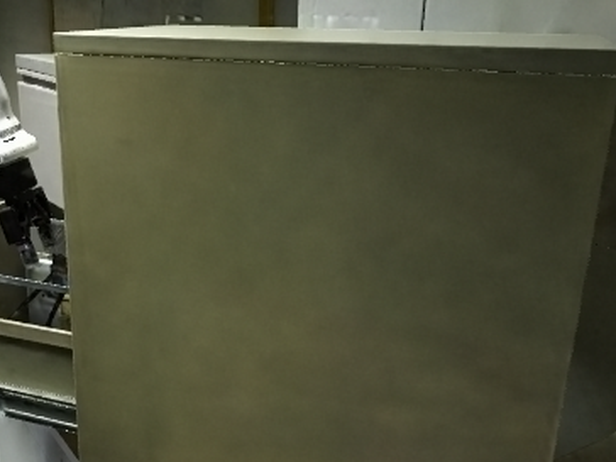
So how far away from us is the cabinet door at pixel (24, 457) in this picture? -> 1.82m.
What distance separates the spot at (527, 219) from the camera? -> 0.92m.
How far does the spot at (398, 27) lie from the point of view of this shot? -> 1.52m.
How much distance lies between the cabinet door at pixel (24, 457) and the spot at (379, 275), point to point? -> 1.27m.
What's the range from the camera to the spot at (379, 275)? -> 0.98m.
